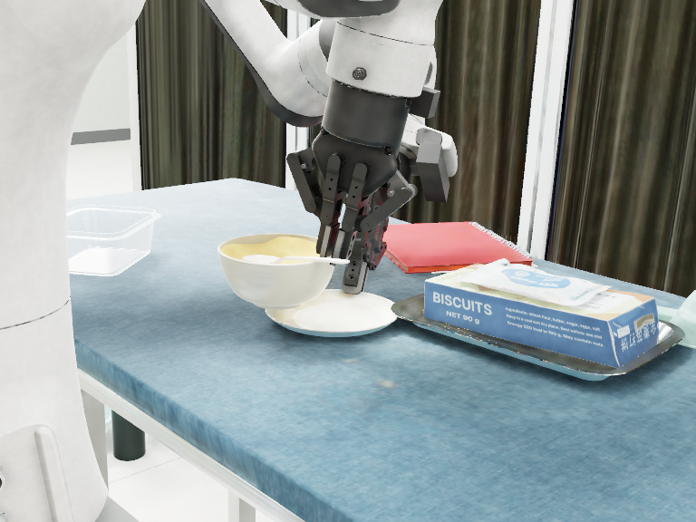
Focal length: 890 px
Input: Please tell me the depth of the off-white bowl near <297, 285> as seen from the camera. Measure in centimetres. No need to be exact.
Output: 83
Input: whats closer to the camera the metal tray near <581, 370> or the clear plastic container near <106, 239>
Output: metal tray
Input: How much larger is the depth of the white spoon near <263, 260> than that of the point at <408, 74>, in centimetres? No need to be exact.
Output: 13
